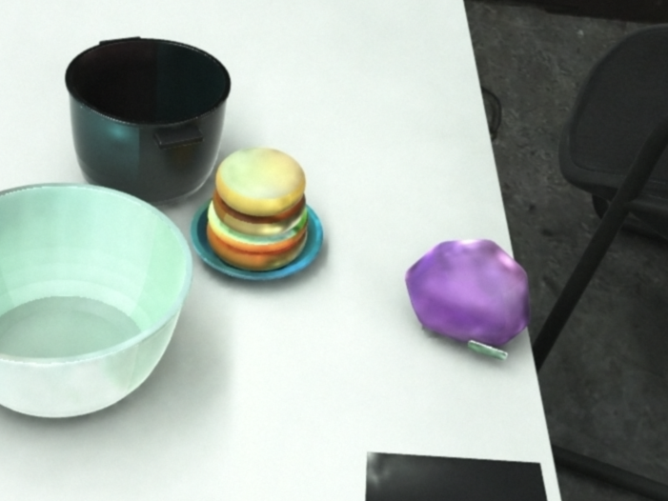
Tell me the distance from the camera to the purple fruit at pixel column 472, row 282. (Unit: centimetres) Format: JSON
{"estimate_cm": 75.1}
What is the depth value of the green bowl at pixel column 40, row 331 (centimetres)? Format: JSON
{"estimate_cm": 75.1}
Distance from camera: which is greater, the black pot at pixel column 136, row 112 or the black chair at pixel column 641, row 130? Format: JSON
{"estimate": "black chair"}
